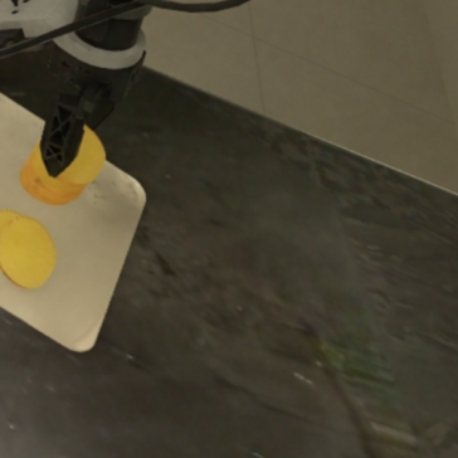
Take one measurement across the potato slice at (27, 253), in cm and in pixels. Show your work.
True span ≈ 5.0 cm
Edge pixels: (2, 229), (49, 275)
Span in the image = √((49 − 2)² + (275 − 229)²) = 66 px
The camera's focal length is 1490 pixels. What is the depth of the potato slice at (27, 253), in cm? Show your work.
Distance = focal length × true span / span in the image = 1490 × 5.0 / 66 = 112.9 cm
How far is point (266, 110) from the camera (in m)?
2.956
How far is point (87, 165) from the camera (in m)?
1.160
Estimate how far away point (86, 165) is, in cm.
115.9
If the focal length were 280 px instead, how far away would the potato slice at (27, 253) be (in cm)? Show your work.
Distance = focal length × true span / span in the image = 280 × 5.0 / 66 = 21.2 cm
